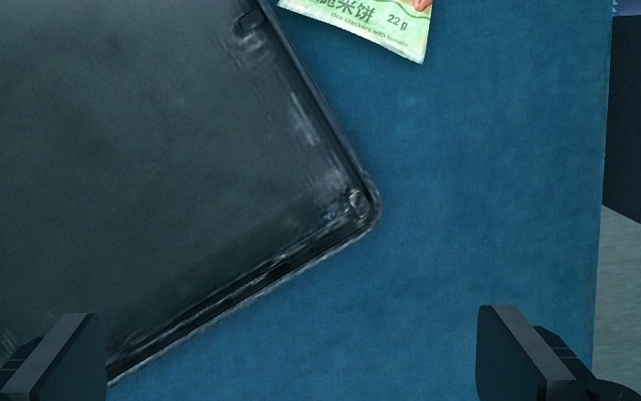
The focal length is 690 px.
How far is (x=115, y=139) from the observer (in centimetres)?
43.2

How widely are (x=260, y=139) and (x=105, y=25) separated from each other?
0.382ft

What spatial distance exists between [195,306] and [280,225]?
79 millimetres

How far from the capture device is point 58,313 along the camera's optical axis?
45.6 centimetres

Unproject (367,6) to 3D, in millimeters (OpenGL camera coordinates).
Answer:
(27, 113, -404)

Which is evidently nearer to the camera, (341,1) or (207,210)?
(341,1)

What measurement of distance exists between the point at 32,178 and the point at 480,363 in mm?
359

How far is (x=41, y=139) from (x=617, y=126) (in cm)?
39.9

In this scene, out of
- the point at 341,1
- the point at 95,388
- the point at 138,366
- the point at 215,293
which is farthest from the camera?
the point at 215,293

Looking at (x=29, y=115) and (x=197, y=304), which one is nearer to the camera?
(x=29, y=115)

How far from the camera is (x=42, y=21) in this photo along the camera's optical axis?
413 mm

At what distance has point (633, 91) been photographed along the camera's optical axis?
0.487 metres

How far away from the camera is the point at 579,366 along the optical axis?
0.129 m

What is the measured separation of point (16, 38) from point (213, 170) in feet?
0.464

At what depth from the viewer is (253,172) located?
1.460ft

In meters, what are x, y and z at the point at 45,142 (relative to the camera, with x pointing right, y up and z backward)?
(-0.172, 0.036, -0.429)

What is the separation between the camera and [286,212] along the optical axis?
45.3cm

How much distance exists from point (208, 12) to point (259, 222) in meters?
0.136

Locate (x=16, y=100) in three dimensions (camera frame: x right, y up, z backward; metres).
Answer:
(-0.187, 0.061, -0.422)

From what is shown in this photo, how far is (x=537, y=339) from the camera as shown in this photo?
5.18 inches

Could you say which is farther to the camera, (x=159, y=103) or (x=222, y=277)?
(x=222, y=277)

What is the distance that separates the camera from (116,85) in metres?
0.425

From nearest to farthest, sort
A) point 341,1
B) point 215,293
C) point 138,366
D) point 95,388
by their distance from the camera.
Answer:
point 95,388 → point 341,1 → point 138,366 → point 215,293
